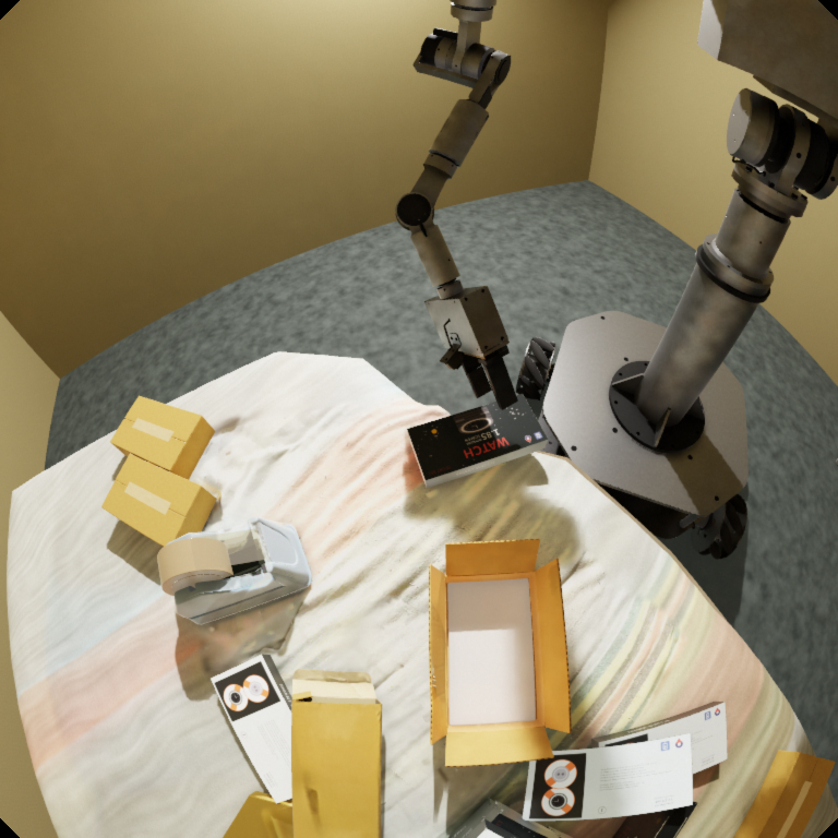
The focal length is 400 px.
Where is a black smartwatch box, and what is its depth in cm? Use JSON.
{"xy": [500, 435], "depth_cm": 60.2}
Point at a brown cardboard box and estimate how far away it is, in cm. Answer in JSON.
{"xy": [153, 488], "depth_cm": 56.2}
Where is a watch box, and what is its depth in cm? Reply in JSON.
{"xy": [655, 778], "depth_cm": 26.0}
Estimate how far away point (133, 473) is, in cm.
58.1
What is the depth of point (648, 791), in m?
0.250
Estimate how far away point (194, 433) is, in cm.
62.7
